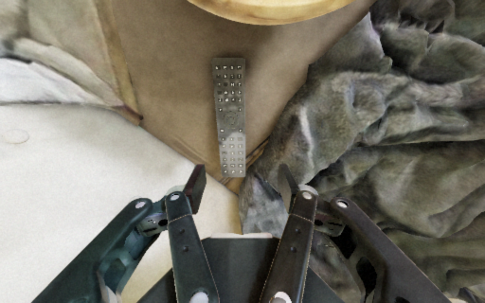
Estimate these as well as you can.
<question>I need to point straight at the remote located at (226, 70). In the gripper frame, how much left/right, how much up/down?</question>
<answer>left by 20 millimeters, up by 87 millimeters</answer>
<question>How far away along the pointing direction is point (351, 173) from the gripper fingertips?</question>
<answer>62 millimeters</answer>
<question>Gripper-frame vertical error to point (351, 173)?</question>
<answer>down by 51 millimeters</answer>
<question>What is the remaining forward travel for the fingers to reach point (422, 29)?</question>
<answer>79 millimeters</answer>
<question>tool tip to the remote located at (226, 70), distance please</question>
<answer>135 millimeters</answer>
